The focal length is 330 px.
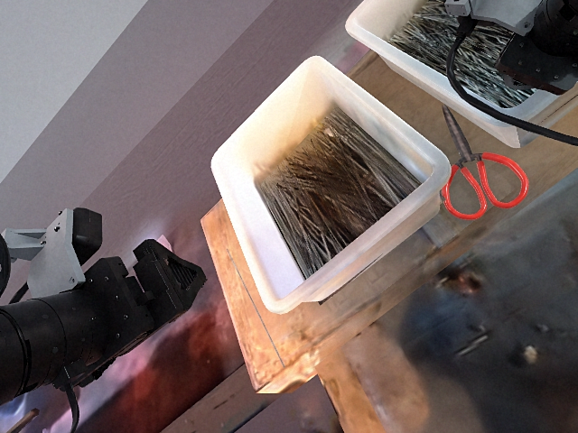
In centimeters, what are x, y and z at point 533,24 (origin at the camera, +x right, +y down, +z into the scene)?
(21.4, -16.8, 29.0)

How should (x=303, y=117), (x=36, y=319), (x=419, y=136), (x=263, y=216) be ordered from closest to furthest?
(x=36, y=319) → (x=419, y=136) → (x=263, y=216) → (x=303, y=117)

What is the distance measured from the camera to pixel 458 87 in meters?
0.313

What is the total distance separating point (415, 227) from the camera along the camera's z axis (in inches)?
20.32

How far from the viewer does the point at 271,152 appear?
29.51 inches

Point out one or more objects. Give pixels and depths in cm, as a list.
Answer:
- red handled shears (461,141): 53.4 cm
- white tray (306,111): 71.8 cm

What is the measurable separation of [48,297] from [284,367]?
42.7 centimetres

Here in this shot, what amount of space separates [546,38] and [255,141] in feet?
1.733

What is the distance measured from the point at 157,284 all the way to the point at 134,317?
0.028 m

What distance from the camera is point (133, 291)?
0.249 metres

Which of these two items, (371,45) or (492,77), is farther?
(371,45)

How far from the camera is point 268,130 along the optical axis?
28.17 inches

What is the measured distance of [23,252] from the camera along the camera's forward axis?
26.5 centimetres

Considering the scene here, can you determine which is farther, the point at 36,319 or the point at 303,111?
the point at 303,111

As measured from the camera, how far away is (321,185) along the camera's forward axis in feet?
2.160

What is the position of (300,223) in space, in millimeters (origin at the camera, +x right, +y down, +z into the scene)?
(22, 13, 651)

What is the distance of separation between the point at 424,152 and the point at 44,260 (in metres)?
0.425

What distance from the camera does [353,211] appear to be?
58.8 centimetres
